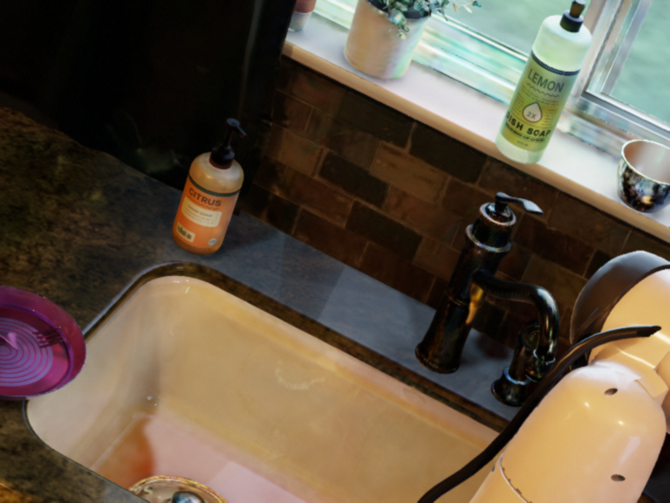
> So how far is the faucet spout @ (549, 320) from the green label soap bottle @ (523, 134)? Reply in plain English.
distance from the faucet spout @ (549, 320) to the green label soap bottle @ (523, 134) is roughly 0.28 metres
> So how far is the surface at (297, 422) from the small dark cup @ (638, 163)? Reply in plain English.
distance from the surface at (297, 422) to the small dark cup @ (638, 163) is roughly 0.54 metres
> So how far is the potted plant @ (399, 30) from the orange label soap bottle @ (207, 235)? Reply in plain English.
distance from the potted plant @ (399, 30) to the orange label soap bottle @ (207, 235) is roughly 0.37 metres
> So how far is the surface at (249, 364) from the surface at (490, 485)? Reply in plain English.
distance from the surface at (249, 364) to the surface at (490, 485) is roughly 0.96 metres
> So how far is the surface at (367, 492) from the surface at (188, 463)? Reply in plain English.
distance from the surface at (367, 492) to the surface at (188, 463) is roughly 0.23 metres
